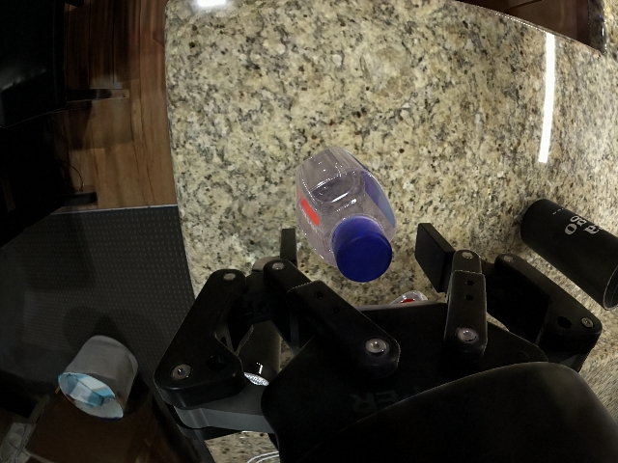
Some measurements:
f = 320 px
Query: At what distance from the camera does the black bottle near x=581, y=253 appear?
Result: 24.7 cm
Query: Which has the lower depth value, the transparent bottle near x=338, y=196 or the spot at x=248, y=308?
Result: the spot at x=248, y=308
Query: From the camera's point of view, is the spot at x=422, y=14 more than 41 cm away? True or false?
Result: false
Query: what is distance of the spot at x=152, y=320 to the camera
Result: 150.7 cm
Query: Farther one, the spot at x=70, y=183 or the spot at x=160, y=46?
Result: the spot at x=70, y=183
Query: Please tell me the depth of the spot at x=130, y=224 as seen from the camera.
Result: 129.5 cm
